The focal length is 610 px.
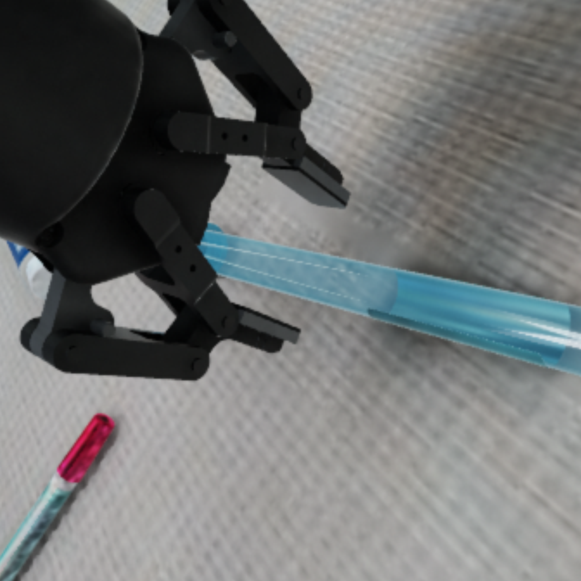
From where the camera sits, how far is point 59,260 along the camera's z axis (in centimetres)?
18.2

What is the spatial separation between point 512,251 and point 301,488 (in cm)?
14.7

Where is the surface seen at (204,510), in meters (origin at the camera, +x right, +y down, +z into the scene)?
(-0.044, 0.115, 0.329)

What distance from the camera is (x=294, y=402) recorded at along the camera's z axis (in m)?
0.314

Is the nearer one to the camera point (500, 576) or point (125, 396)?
point (500, 576)

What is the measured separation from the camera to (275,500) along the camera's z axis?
303 mm

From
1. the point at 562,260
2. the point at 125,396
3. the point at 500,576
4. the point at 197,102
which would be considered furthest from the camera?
the point at 125,396

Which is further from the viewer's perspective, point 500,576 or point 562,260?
point 562,260

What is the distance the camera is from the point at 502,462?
0.790ft

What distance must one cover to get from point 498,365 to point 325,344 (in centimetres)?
9.1

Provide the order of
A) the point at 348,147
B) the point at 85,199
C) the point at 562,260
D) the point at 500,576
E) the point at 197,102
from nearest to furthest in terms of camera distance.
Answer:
the point at 85,199 → the point at 197,102 → the point at 500,576 → the point at 562,260 → the point at 348,147

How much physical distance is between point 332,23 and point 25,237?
0.291 metres

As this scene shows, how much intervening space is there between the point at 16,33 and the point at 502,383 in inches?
8.25

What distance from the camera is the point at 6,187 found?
0.150m

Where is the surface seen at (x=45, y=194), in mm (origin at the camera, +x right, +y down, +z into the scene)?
(-61, -24, 155)

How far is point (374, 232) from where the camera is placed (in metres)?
0.316

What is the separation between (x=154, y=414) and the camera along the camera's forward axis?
37.8cm

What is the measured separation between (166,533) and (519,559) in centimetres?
19.2

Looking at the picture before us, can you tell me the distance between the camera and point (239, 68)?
0.224 metres

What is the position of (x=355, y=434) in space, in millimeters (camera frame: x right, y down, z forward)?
(30, 66, 286)

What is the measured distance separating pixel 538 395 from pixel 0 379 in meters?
0.429

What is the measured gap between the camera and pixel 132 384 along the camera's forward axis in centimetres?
40.1
